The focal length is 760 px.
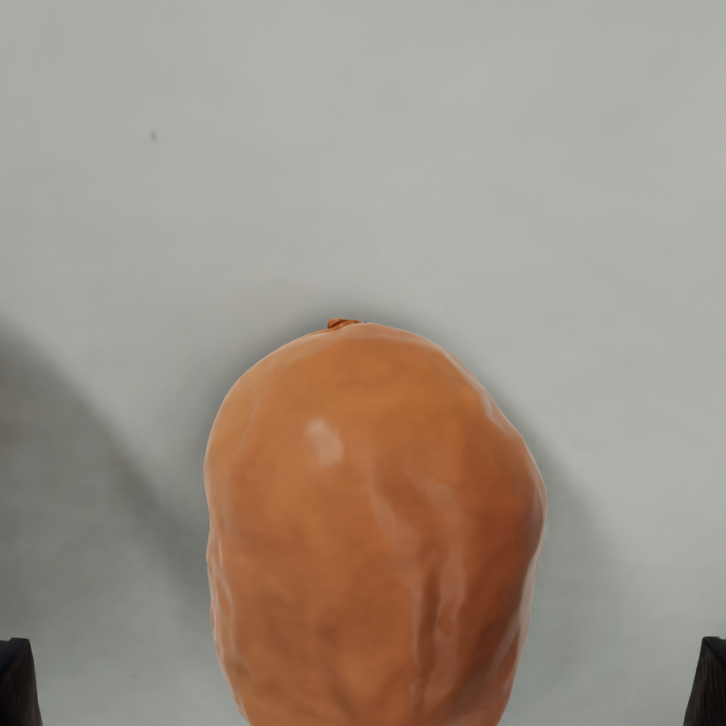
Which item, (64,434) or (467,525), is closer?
(467,525)

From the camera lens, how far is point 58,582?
0.191 m

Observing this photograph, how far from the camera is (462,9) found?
0.128 meters

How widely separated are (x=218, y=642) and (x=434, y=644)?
42mm

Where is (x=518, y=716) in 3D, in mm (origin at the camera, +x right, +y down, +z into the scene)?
(44, 100, 215)

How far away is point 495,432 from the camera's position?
0.420ft

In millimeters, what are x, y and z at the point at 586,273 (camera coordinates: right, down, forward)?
(45, -18, 151)

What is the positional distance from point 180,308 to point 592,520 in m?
0.108

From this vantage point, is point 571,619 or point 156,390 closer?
point 156,390

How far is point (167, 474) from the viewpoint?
0.574 feet

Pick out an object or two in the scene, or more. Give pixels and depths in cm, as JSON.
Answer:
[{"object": "orange-brown potato", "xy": [324, 641], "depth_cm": 11.8}]

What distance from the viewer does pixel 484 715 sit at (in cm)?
13.5

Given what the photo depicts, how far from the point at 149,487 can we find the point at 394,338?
79 mm

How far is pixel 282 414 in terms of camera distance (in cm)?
11.9

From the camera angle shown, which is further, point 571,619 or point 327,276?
point 571,619

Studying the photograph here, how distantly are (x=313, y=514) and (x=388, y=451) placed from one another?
15 millimetres

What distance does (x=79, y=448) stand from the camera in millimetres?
172

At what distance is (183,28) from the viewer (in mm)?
130
